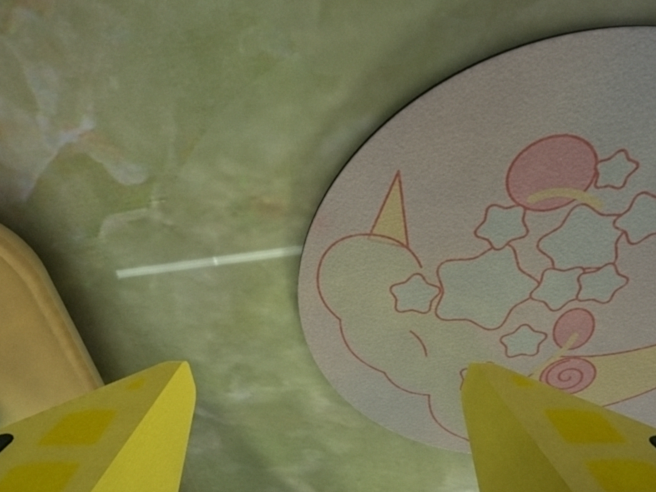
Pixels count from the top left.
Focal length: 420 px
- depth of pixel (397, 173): 5.1in
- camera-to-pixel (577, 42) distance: 4.3in
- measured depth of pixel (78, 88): 4.9in
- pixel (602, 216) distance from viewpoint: 5.2in
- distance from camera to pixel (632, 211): 5.2in
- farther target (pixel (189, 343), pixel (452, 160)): pixel (189, 343)
